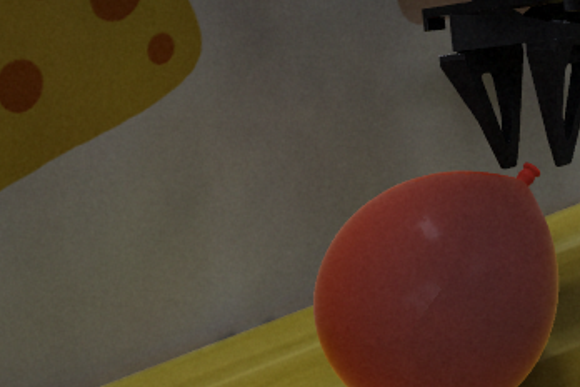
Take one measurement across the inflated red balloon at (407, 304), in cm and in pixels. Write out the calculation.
True size ≈ 13.3 cm
Opposite edges: (315, 323), (558, 274)
Size in pixels = √((558 - 315)² + (323 - 274)²) = 248 px
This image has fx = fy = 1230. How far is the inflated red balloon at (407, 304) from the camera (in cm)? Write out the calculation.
Distance = focal length × true size / size in pixels = 1230 × 13.3 / 248 = 66.0 cm
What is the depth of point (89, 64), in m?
0.78
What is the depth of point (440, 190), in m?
0.66
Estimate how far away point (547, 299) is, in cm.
65.3
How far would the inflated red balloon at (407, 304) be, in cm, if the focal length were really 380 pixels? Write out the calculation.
Distance = focal length × true size / size in pixels = 380 × 13.3 / 248 = 20.4 cm
